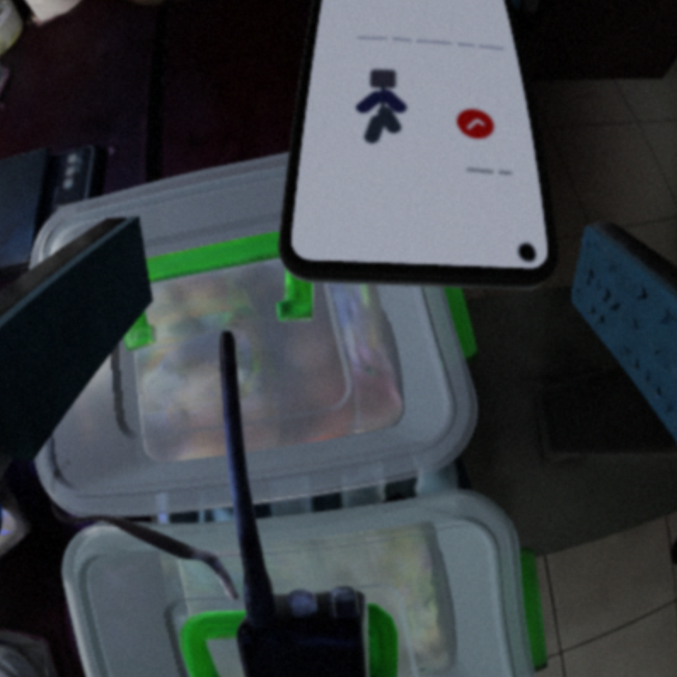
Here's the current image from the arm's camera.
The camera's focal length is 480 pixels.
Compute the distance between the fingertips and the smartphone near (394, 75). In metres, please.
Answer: ~0.072 meters.
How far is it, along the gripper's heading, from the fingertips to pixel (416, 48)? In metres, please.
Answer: ~0.070 meters.
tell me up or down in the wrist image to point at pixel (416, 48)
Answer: Up.
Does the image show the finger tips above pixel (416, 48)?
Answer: No.
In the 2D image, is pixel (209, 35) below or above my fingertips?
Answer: Above.
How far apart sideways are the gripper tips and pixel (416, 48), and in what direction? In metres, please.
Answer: Right 0.018 meters.
